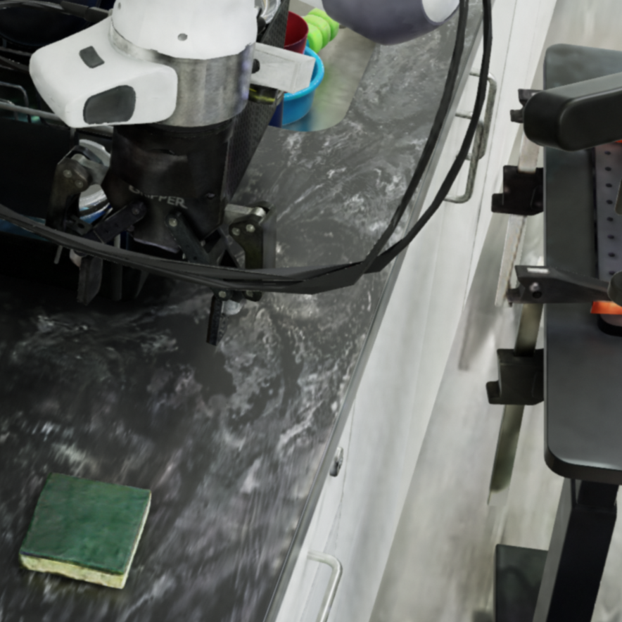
<question>How far is the spot at pixel (509, 91) from where the picture was taken?
[A] 478 cm
[B] 272 cm</question>
<answer>[B]</answer>
<question>How far is the spot at pixel (433, 613) from where the picture was taken?
[A] 163 cm
[B] 385 cm
[C] 106 cm
[D] 250 cm</question>
<answer>[D]</answer>
<question>How far is the spot at pixel (547, 200) from where the picture was taken?
[A] 177 cm
[B] 386 cm
[C] 841 cm
[D] 1835 cm</question>
<answer>[A]</answer>
<question>How far is the spot at pixel (404, 457) from where the picture was taken?
[A] 231 cm
[B] 458 cm</question>
<answer>[A]</answer>
<question>How far is the spot at pixel (440, 20) from where the picture was taken?
[A] 119 cm
[B] 21 cm
[C] 66 cm
[D] 37 cm</question>
<answer>[A]</answer>
<question>How far is the spot at pixel (551, 312) from where the picture was taken?
[A] 165 cm
[B] 325 cm</question>
<answer>[A]</answer>
<question>What's the length of the vector from the spot at pixel (509, 91) to the spot at pixel (551, 312)?
[A] 53 cm
[B] 25 cm
[C] 112 cm</question>
<answer>[C]</answer>
<question>Quick one: depth of the spot at pixel (319, 136)?
[A] 333 cm
[B] 175 cm</question>
<answer>[B]</answer>
